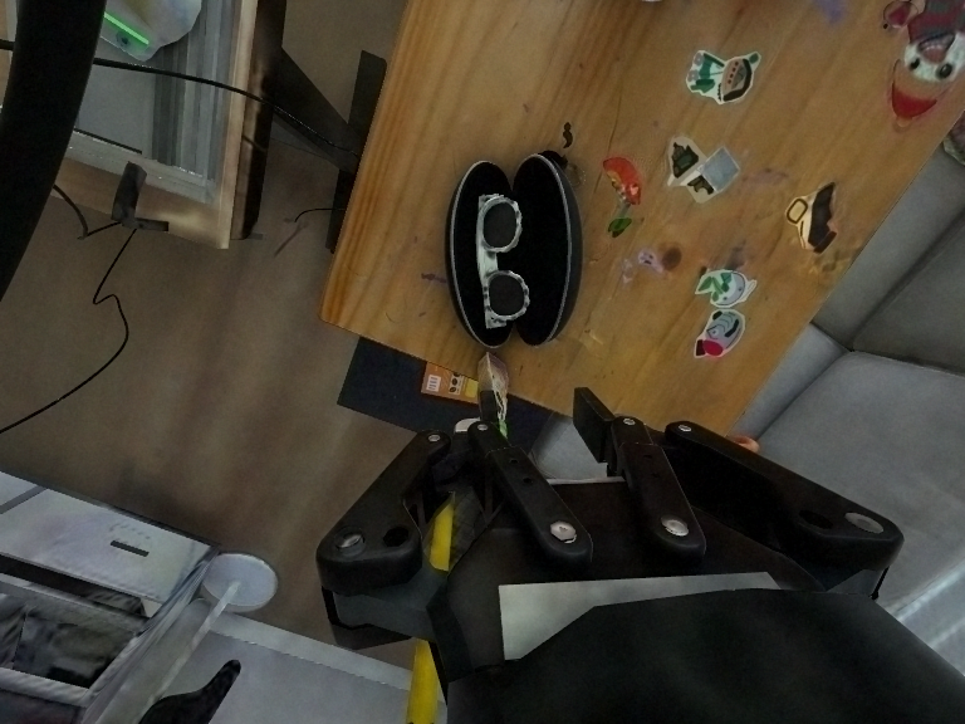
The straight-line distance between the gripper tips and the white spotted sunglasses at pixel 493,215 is 8 inches.
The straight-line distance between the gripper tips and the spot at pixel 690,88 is 13 inches.
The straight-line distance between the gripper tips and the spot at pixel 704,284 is 11 inches.
